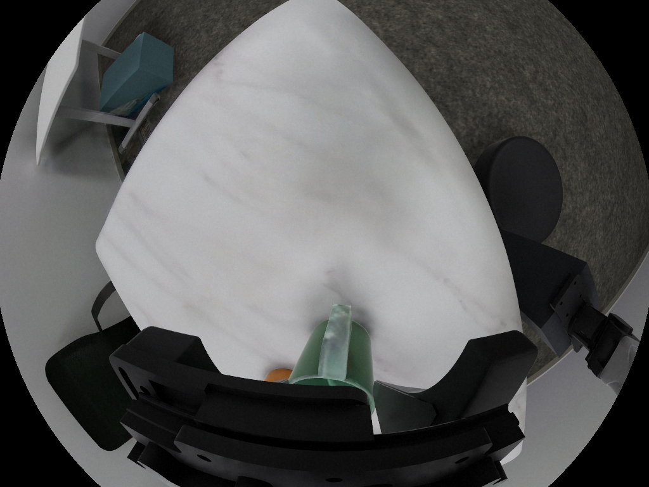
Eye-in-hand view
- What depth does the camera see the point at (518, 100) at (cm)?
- about 67.3 centimeters
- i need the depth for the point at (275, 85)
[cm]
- about 22.1 centimeters
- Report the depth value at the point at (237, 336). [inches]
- about 12.2 inches
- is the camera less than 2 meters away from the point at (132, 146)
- yes
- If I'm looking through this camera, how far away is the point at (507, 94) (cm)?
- about 68.1 centimeters
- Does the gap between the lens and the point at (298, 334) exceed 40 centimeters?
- no
